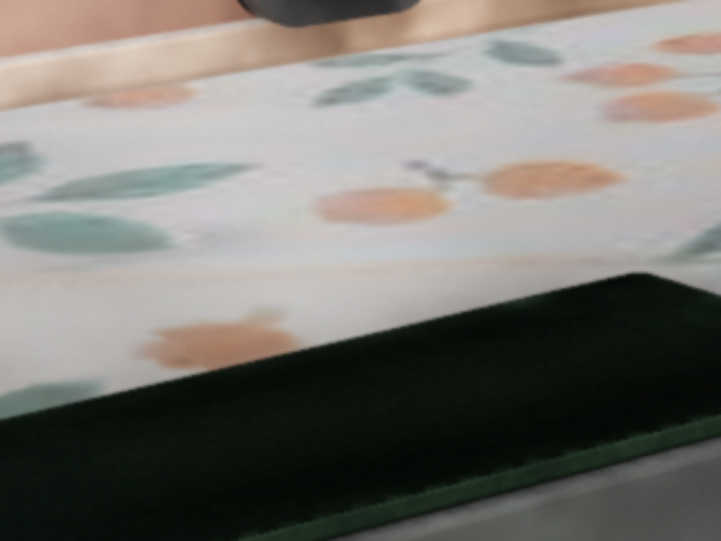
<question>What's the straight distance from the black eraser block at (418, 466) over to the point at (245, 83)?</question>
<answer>~30.8 cm</answer>
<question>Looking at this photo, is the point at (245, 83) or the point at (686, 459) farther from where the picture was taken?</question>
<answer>the point at (245, 83)</answer>
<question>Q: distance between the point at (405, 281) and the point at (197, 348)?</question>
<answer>~4.2 cm</answer>
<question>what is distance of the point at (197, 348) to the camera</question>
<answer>~49.0 cm</answer>
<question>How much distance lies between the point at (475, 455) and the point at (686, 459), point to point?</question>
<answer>~2.3 cm</answer>
